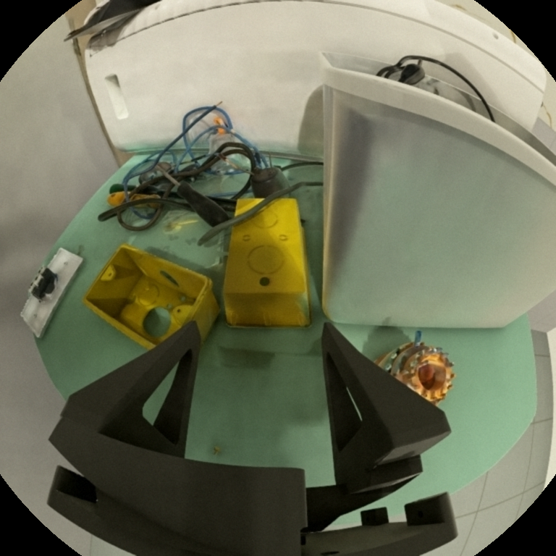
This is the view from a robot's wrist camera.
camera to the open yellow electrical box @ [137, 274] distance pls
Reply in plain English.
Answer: It's roughly 20.6 cm from the lens.
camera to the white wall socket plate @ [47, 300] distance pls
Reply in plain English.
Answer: It's roughly 19.5 cm from the lens.
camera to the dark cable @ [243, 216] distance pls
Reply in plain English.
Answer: It's roughly 17.6 cm from the lens.
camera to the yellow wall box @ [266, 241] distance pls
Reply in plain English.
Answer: It's roughly 17.8 cm from the lens.
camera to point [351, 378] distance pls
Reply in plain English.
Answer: It's roughly 7.1 cm from the lens.
